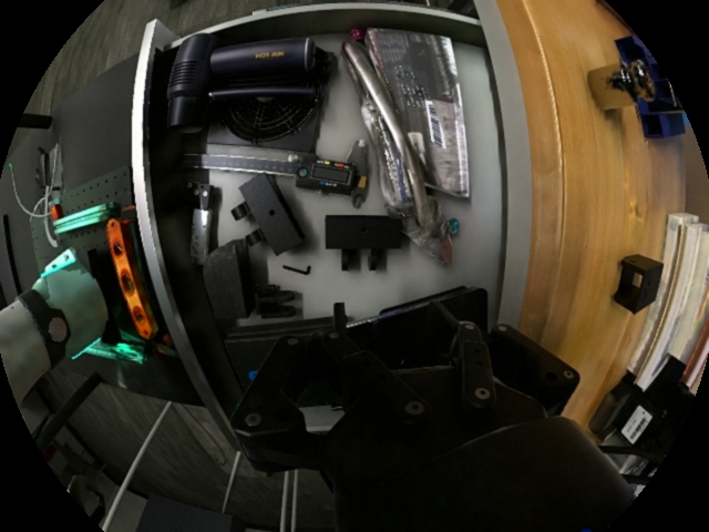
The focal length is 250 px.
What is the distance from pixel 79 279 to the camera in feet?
0.728

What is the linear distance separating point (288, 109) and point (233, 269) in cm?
18.1

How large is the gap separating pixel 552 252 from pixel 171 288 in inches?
13.62

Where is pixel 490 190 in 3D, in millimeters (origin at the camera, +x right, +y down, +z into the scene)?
(170, -95, 274)

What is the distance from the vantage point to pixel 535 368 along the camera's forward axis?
88mm

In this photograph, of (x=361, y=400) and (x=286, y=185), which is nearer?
(x=361, y=400)

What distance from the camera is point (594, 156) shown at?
0.125 m

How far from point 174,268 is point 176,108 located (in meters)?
0.166

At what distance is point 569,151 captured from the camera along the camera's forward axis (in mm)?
123

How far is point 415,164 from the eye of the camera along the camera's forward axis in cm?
21.2

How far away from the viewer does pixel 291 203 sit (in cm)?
26.1

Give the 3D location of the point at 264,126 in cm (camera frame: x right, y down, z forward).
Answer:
(-9.7, -15.0, 23.1)

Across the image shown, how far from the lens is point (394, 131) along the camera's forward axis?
203 millimetres

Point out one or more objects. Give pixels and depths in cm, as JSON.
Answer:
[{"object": "bagged pack", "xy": [412, 154], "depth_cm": 20.9}, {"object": "digital caliper", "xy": [310, 165], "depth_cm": 24.0}, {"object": "hot air gun", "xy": [192, 71], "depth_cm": 15.5}, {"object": "spirit level", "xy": [133, 293], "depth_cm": 28.8}, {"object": "black bracket", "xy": [343, 231], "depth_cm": 24.1}]

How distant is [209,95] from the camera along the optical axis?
183mm

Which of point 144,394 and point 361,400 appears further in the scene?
point 144,394

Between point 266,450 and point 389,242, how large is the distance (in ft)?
0.702

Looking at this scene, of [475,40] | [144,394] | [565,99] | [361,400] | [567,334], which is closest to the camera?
[361,400]
